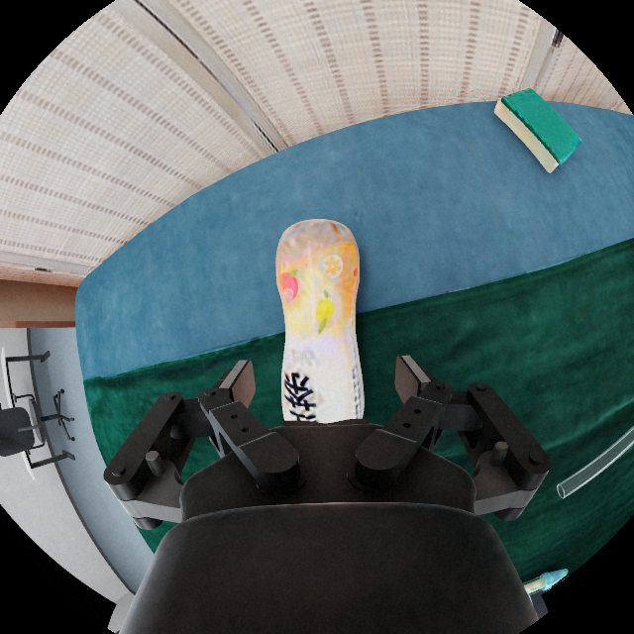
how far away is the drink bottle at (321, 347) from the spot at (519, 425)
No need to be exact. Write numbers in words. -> thirteen centimetres
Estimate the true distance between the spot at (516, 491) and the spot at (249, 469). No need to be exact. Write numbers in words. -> eight centimetres
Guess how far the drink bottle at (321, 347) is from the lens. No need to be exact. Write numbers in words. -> seventeen centimetres
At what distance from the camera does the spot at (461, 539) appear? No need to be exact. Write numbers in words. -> two centimetres
